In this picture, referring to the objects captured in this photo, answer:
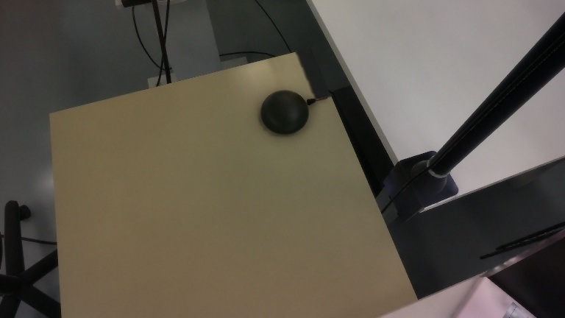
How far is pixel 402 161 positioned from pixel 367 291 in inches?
7.86

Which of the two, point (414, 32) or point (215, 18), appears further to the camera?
point (215, 18)

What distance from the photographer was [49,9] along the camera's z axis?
169.9 centimetres

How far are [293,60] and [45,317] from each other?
1141 mm

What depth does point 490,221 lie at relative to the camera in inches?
50.87

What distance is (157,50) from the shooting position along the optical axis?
160.2cm

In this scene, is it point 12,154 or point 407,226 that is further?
point 12,154

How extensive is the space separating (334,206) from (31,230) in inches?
47.21

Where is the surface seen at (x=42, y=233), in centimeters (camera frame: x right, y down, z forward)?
(-83.7, 26.0, 128.0)

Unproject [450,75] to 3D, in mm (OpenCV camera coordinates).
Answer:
(285, -141, 622)

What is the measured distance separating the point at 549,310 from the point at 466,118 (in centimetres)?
28.9

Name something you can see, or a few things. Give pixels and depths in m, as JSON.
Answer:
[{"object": "stool", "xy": [23, 291], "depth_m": 1.080}, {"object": "black rounded dome", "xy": [281, 116], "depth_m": 0.628}]

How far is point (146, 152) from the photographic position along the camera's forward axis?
63.2 centimetres

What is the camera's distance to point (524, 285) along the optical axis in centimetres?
48.0

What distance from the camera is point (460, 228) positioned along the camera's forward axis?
1.282 meters

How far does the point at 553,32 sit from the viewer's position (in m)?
0.270

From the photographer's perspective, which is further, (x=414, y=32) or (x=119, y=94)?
(x=119, y=94)

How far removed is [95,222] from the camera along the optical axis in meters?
0.583
